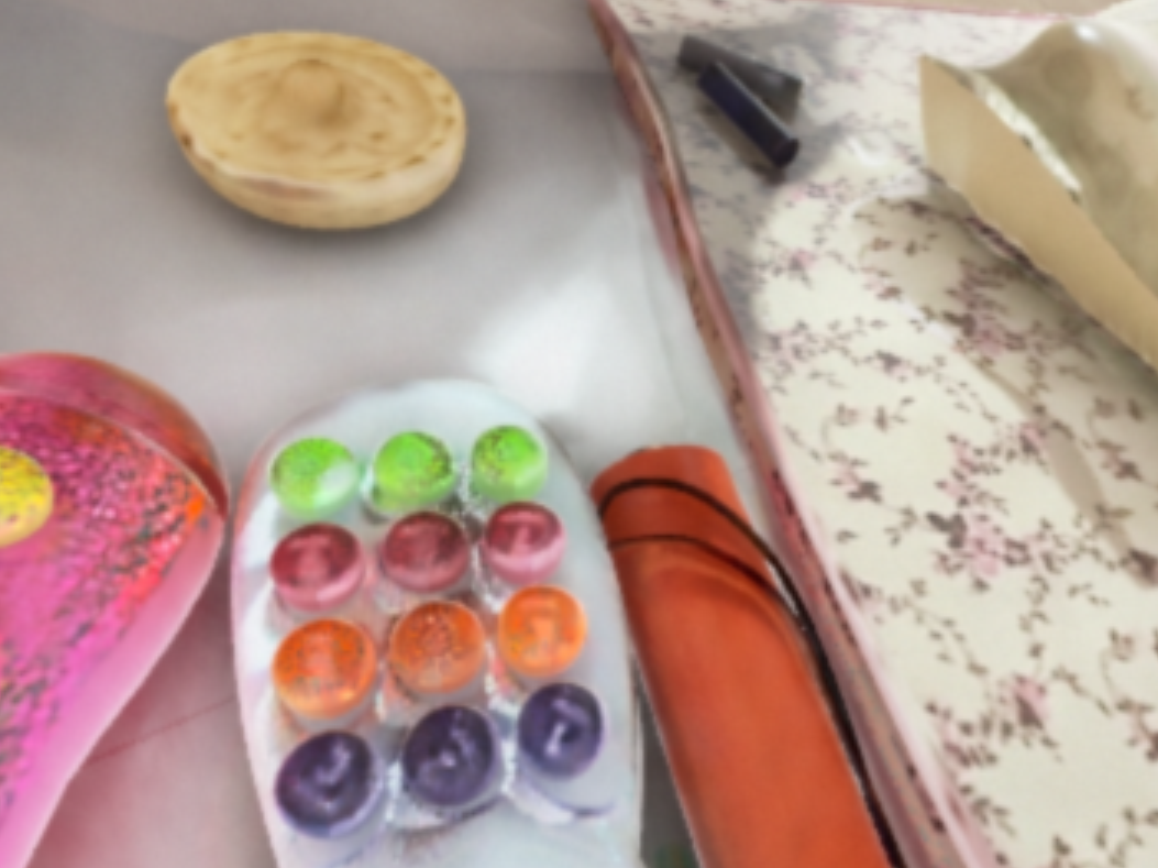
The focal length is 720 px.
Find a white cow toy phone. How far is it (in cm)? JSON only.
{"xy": [466, 668], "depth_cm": 10.9}
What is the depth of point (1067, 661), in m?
0.153
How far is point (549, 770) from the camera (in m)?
0.104
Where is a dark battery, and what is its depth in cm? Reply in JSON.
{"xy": [734, 103], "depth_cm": 22.9}
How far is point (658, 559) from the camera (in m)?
0.136
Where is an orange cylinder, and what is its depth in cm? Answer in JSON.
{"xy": [677, 582], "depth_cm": 13.3}
